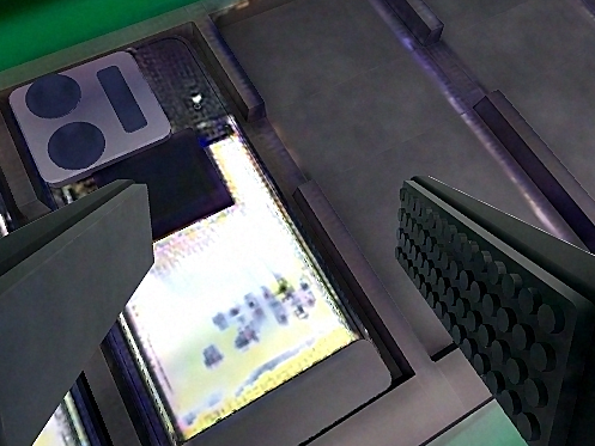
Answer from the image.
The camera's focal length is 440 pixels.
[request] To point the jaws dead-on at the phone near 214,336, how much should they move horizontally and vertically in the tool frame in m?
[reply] 0.019m left and 0.047m down.
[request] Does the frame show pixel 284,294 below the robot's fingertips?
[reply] Yes.
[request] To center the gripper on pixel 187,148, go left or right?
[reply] Left.
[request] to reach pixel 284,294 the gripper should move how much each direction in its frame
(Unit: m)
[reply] 0.004m right, 0.037m down and 0.030m forward.
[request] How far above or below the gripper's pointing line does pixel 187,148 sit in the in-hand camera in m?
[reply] 0.008m up.
